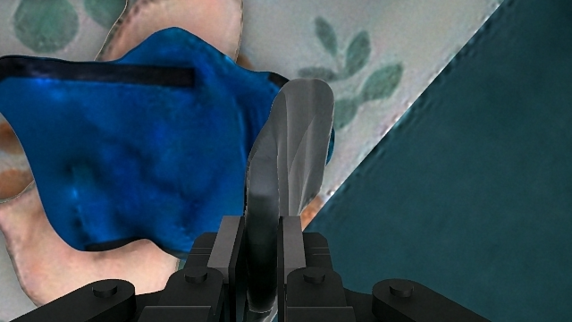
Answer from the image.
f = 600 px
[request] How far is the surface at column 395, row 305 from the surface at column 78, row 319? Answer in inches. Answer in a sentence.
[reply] Between the surface at column 395, row 305 and the surface at column 78, row 319, the distance is 2.4 inches.
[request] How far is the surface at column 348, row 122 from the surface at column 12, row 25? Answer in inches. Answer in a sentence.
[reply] Between the surface at column 348, row 122 and the surface at column 12, row 25, the distance is 7.5 inches.
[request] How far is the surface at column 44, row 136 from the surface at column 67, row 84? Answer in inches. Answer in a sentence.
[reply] Between the surface at column 44, row 136 and the surface at column 67, row 84, the distance is 1.2 inches.
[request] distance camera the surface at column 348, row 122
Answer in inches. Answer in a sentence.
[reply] The camera is separated from the surface at column 348, row 122 by 13.1 inches.
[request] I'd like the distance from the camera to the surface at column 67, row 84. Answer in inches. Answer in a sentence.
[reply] The surface at column 67, row 84 is at a depth of 11.8 inches.
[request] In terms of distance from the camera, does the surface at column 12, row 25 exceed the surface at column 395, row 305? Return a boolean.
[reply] true
